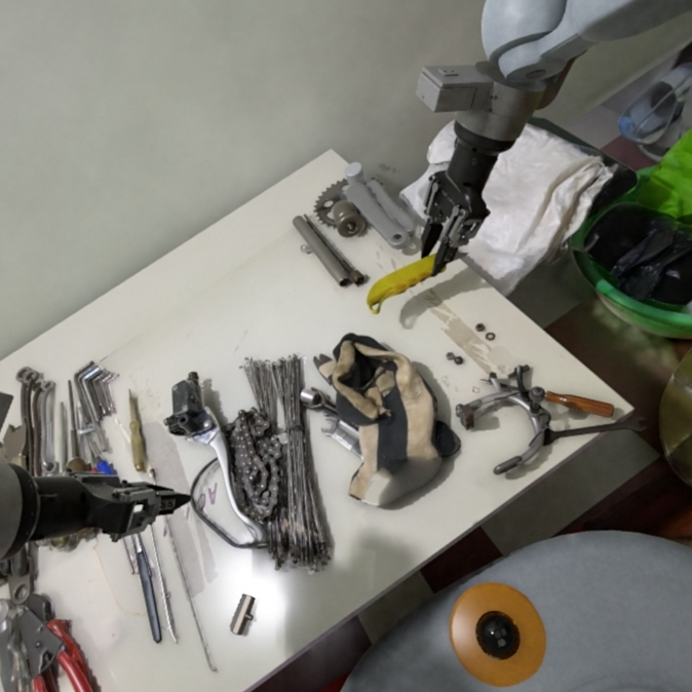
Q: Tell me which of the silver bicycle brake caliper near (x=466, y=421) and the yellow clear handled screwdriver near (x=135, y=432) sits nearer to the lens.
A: The silver bicycle brake caliper.
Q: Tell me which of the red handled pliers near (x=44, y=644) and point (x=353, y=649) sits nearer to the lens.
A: The red handled pliers near (x=44, y=644).
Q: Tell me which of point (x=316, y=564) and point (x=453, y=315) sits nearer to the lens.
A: Point (x=316, y=564).
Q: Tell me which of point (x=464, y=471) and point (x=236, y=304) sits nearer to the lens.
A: Point (x=464, y=471).
